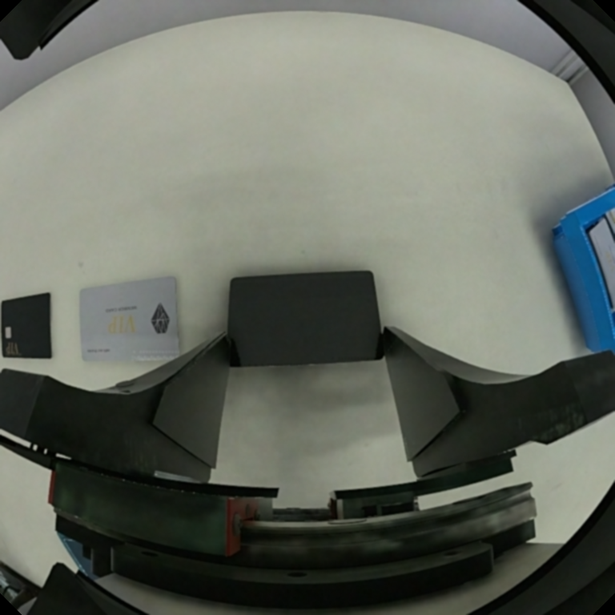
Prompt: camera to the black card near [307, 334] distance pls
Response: 15.6 cm.

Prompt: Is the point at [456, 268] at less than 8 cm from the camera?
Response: Nope.

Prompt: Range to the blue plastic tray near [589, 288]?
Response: 14.7 cm.

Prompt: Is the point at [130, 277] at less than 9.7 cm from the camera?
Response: Nope.

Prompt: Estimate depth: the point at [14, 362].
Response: 16.3 cm.

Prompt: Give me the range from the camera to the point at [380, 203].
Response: 18.6 cm.

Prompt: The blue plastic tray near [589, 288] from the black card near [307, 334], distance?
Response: 21.9 cm.

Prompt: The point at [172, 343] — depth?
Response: 17.1 cm.

